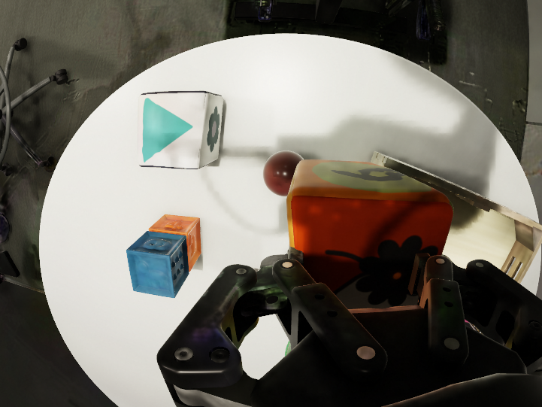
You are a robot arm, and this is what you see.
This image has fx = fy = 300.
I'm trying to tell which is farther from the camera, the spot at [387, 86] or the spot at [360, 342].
The spot at [387, 86]
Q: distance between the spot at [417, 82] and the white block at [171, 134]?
0.296m
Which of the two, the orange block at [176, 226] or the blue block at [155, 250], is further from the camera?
The orange block
